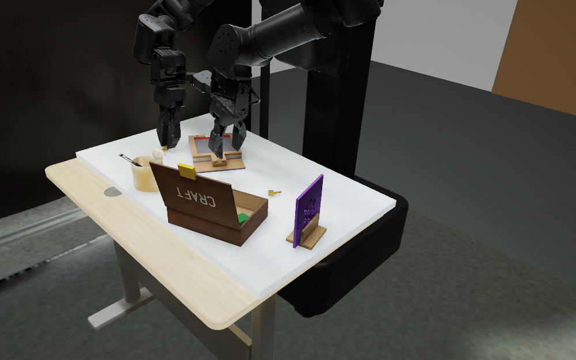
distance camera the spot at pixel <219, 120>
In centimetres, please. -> 107.5 cm
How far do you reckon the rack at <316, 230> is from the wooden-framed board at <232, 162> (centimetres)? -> 39.6 cm
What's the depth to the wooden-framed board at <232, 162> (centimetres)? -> 128.8 cm
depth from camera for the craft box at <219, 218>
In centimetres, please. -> 93.5 cm
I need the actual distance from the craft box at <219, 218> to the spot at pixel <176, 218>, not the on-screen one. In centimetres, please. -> 13.0 cm
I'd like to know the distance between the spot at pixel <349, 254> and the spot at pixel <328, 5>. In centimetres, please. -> 80.2 cm
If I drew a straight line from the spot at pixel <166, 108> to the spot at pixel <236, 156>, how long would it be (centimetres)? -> 25.2 cm
